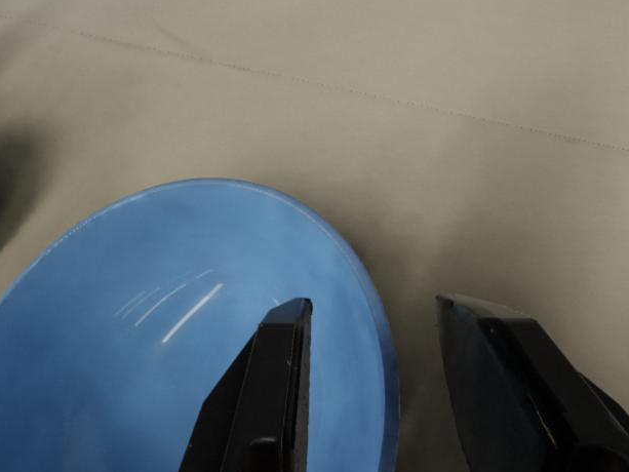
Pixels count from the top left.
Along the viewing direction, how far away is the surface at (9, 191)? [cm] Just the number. 25.0
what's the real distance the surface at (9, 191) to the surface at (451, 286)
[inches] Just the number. 10.5
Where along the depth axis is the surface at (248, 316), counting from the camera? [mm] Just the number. 161
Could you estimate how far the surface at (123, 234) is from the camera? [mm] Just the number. 145
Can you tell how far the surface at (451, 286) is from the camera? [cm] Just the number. 15.5
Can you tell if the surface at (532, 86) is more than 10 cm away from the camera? yes
